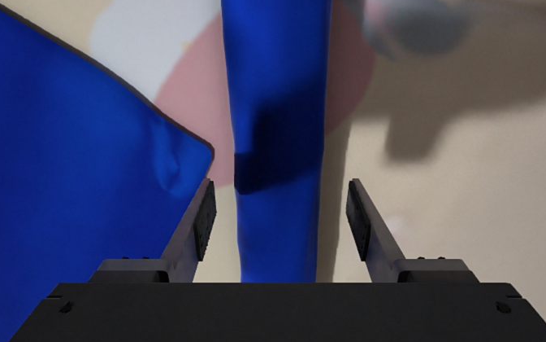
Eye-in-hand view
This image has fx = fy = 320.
range to the point at (x=169, y=88): 8.0 in
3D dist the point at (x=245, y=303) to the point at (x=0, y=53): 7.6 in
the point at (x=0, y=53) depth value: 7.1 in
farther from lens, the point at (x=275, y=54) or the point at (x=245, y=303): the point at (x=275, y=54)
further back: the point at (x=209, y=76) or the point at (x=374, y=140): the point at (x=374, y=140)
measured depth of the point at (x=413, y=137): 9.4 in
